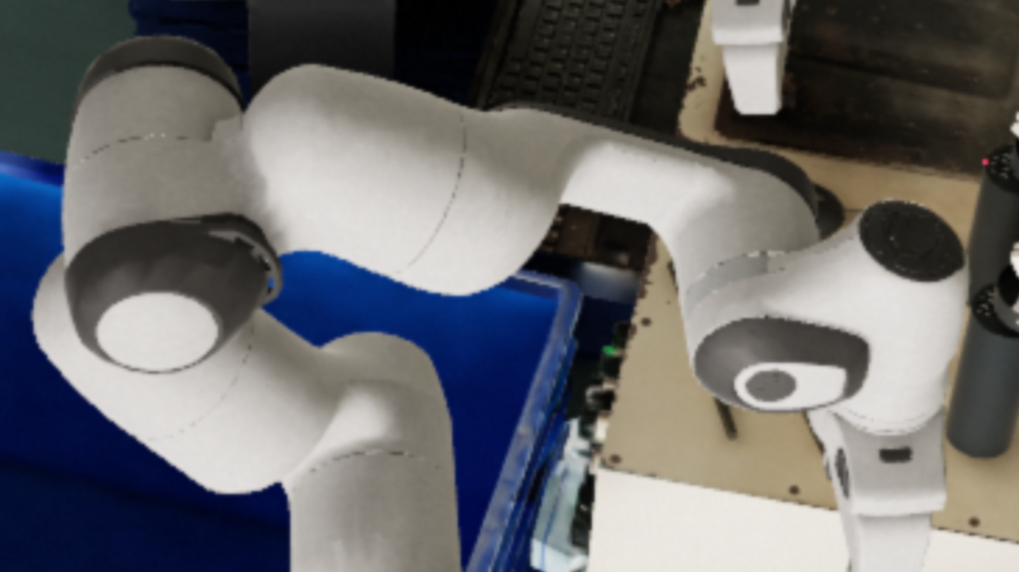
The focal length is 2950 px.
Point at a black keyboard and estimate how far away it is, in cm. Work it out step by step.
Location: (565, 54)
Endpoints: (522, 11), (644, 44)
Apparent size = √((644 − 522)² + (44 − 11)²) = 126 px
True size ≈ 12.6 cm
Depth = focal length × true size ÷ apparent size = 2950 × 12.6 ÷ 126 = 295.0 cm
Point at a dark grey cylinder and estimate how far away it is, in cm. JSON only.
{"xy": [1003, 369], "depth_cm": 240.0}
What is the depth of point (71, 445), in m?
2.897
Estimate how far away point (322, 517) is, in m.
1.900
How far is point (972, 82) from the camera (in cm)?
279.7
